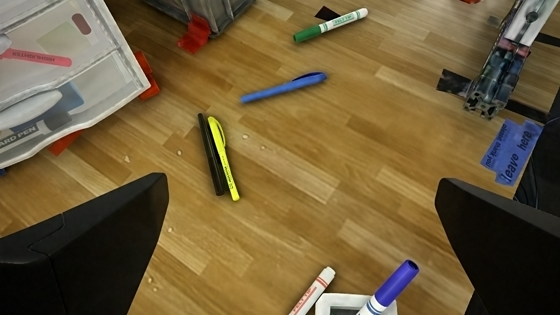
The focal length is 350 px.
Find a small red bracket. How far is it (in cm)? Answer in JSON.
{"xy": [200, 30], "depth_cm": 59.6}
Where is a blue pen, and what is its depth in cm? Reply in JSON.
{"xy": [245, 99], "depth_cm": 52.9}
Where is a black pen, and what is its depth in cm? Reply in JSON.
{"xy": [221, 186], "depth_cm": 46.1}
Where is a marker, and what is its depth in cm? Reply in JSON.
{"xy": [309, 295], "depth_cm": 39.3}
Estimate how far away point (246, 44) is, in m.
0.59
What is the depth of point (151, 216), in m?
0.10
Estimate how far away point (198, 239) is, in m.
0.44
